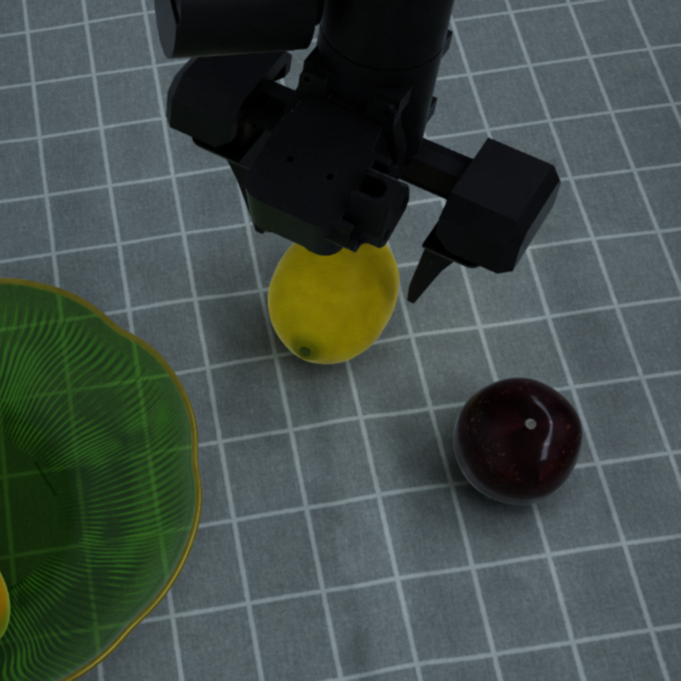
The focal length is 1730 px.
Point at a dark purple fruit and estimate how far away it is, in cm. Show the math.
Pixel: (520, 462)
Edge pixels: (460, 412), (573, 468)
Size in pixels = sqrt((573 - 460)**2 + (468 - 412)**2) = 126 px
Actual size ~ 6.1 cm
Depth = focal length * actual size / size in pixels = 1730 * 6.1 / 126 = 83.8 cm
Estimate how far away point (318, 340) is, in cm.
88.2
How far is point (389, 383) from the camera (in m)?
0.922
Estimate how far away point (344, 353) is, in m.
0.892
